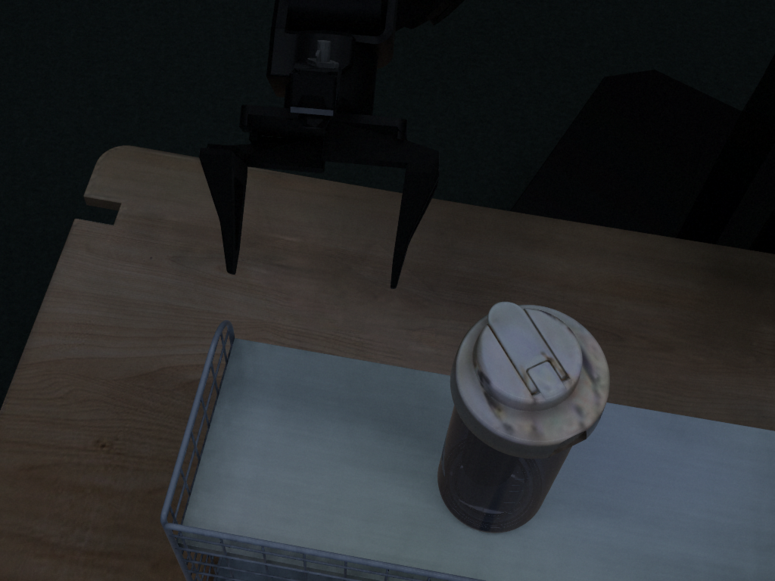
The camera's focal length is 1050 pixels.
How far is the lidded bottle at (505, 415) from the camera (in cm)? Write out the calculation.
True size ≈ 7.0 cm
Edge pixels: (451, 393), (576, 444)
Size in the image = sqrt((576 - 451)^2 + (444 - 393)^2) = 135 px
Distance from the camera = focal length * true size / size in the image = 1050 * 7.0 / 135 = 54.4 cm
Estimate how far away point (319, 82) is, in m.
0.567
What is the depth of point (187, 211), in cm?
104.1
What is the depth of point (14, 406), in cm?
92.9
